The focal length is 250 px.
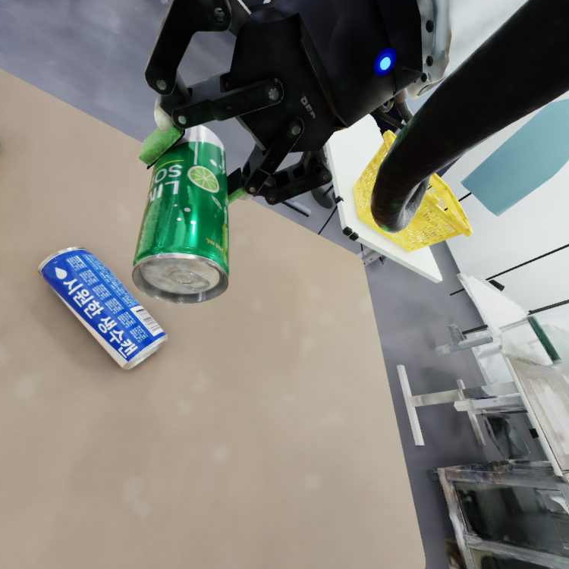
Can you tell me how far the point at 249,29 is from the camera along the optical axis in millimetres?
126

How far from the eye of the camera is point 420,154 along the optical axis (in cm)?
8.6

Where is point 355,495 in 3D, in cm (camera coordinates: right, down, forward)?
(10.4, 30.8, 36.7)

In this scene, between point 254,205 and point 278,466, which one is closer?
point 278,466

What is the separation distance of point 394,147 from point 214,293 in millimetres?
126

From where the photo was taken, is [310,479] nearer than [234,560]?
No

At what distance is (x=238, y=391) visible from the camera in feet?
1.117

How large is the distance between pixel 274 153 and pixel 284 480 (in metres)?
0.372

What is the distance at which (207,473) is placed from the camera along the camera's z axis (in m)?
0.280

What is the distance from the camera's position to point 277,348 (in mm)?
407

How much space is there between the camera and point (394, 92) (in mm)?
146

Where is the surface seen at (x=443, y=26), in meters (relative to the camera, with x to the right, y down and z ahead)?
(0.072, -0.117, 0.113)

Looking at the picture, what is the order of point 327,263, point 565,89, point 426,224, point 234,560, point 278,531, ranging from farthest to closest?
point 426,224
point 327,263
point 278,531
point 234,560
point 565,89

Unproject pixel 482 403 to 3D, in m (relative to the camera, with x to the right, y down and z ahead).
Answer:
(1.175, 0.709, 1.482)

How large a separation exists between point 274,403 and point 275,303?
0.538 feet

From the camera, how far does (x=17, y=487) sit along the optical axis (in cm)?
20.6

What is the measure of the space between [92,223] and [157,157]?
0.234 m

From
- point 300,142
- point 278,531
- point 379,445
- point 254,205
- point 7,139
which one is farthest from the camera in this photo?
point 254,205

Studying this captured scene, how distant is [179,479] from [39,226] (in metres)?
0.327

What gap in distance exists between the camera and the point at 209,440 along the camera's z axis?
0.296 metres

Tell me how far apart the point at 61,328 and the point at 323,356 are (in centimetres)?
36.9

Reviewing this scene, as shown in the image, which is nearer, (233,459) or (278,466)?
(233,459)

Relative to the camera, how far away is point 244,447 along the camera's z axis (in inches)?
12.32
